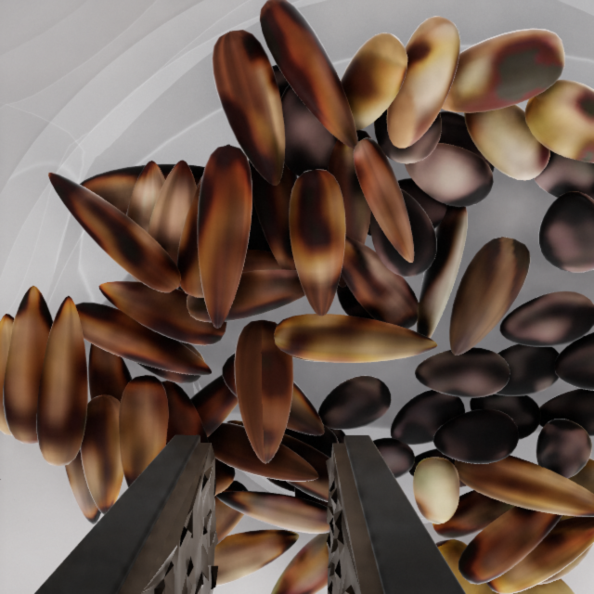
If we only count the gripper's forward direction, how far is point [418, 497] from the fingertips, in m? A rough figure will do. 0.02 m
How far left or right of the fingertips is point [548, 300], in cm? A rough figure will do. right by 5 cm
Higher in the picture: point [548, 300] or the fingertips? point [548, 300]
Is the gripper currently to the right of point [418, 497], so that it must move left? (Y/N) N
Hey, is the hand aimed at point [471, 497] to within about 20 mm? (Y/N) N
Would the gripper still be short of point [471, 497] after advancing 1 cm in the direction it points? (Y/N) Y
